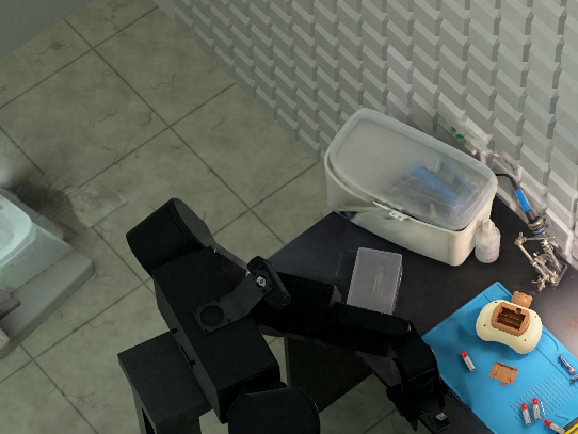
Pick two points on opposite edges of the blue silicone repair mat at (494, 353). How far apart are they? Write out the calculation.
Physical size ≈ 32.1 cm
Endpoints: (455, 312), (565, 427)
Apparent size = √((565 − 455)² + (427 − 312)²) = 159 px
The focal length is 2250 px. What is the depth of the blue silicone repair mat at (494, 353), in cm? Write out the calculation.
Depth = focal length × physical size ÷ apparent size = 2250 × 32.1 ÷ 159 = 454.2 cm
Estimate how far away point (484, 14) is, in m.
4.262
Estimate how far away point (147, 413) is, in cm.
376.6
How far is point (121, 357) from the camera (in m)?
3.814
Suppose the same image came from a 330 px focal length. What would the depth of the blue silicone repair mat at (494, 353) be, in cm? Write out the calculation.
Depth = focal length × physical size ÷ apparent size = 330 × 32.1 ÷ 159 = 66.6 cm
